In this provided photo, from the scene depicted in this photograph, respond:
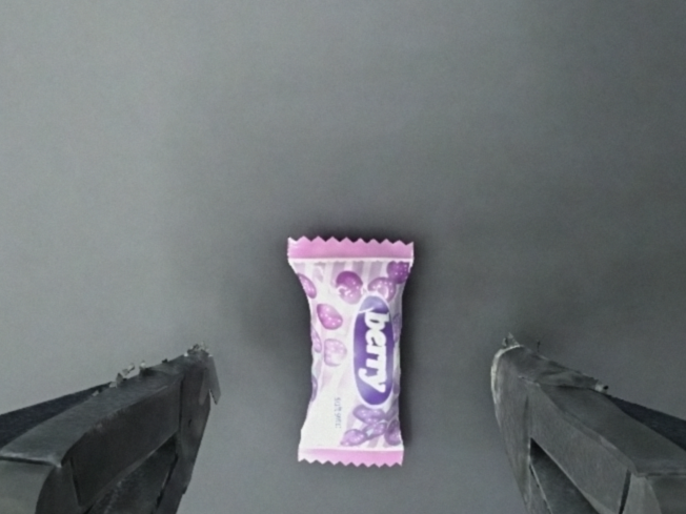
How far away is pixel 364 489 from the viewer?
0.201m

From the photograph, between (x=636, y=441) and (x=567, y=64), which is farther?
(x=567, y=64)

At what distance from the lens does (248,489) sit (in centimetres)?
20.3

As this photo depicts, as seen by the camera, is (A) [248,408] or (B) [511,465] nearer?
(B) [511,465]

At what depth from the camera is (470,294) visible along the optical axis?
175mm

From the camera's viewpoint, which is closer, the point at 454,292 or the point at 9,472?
the point at 9,472

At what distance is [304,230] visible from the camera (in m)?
0.170

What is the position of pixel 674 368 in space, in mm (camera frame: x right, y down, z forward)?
(77, 26, 181)

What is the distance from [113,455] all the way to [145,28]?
3.37 inches

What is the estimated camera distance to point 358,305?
0.163 metres

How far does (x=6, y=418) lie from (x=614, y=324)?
130 mm

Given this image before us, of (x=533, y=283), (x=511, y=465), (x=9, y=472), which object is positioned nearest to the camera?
(x=9, y=472)

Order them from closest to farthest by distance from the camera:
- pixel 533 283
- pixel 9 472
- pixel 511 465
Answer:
pixel 9 472 → pixel 511 465 → pixel 533 283

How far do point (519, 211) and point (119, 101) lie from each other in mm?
89

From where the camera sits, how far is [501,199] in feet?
0.541

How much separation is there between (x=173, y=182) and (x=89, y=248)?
0.027 metres

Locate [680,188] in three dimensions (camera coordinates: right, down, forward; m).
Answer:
(0.071, -0.014, 0.162)

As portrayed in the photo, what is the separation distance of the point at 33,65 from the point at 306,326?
0.083 metres

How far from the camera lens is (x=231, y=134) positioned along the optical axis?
0.161m

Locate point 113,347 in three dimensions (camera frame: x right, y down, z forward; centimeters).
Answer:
(-5.6, 2.2, 18.6)

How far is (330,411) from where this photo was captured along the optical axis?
0.574 feet

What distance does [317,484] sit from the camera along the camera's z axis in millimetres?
201

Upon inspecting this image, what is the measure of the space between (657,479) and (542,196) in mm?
82
